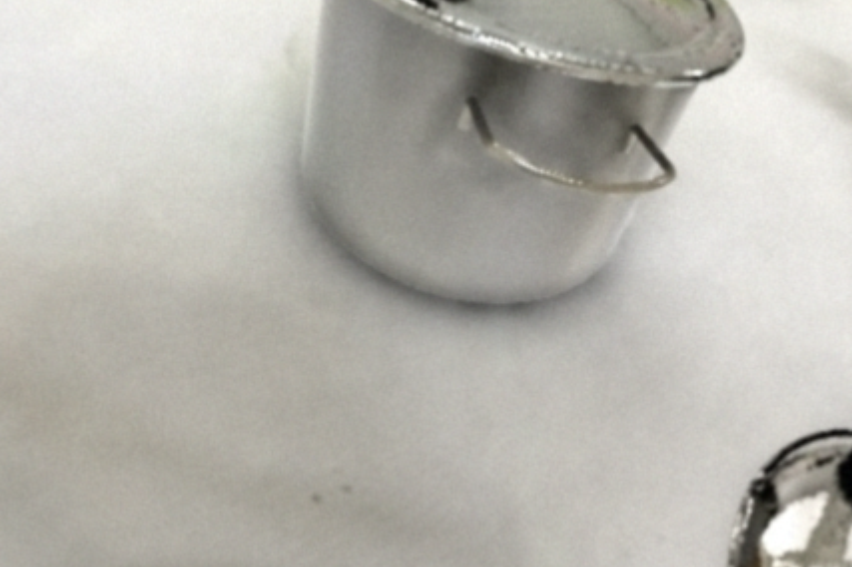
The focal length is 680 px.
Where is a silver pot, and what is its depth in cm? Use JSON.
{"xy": [469, 186], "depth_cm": 13.2}
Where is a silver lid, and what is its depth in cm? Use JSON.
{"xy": [603, 20], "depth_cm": 12.8}
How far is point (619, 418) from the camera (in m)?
0.144
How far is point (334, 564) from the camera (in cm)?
10.4
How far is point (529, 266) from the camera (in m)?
0.149
